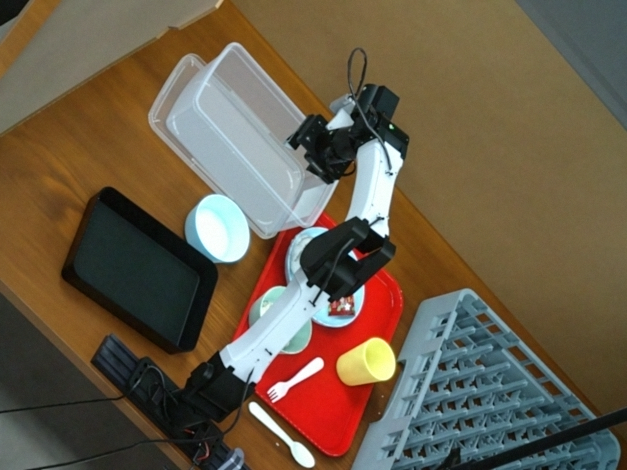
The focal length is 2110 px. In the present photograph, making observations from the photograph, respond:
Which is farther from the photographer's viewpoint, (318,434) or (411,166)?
(411,166)

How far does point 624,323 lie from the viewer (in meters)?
4.042

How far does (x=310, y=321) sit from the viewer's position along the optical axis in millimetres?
3674

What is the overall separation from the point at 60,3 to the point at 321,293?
0.692 meters

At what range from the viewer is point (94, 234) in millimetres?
3459

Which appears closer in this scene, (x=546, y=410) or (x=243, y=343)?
(x=243, y=343)

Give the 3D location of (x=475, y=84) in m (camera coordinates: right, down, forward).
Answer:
(0.289, -0.268, 3.762)

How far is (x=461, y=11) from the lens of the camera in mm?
3655

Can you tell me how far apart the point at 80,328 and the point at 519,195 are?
3.106 ft

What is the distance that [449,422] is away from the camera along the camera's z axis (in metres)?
3.900

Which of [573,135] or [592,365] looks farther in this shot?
[592,365]

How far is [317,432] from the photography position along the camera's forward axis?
3.678 metres

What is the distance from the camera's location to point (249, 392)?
11.010 ft

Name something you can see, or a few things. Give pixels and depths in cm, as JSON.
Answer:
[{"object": "light blue bowl", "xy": [215, 215], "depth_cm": 365.6}, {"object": "white spoon", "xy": [255, 410], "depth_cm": 358.9}, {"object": "white fork", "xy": [318, 363], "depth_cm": 371.9}, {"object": "grey dishwasher rack", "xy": [429, 330], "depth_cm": 387.8}, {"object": "black tray", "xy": [171, 302], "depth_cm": 353.2}, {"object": "yellow cup", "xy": [367, 367], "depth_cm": 368.7}]

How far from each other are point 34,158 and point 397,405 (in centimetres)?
81.6

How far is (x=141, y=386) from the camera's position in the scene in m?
3.394

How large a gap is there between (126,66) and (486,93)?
647 millimetres

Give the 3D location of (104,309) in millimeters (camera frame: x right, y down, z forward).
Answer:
(-341, 122, 3431)
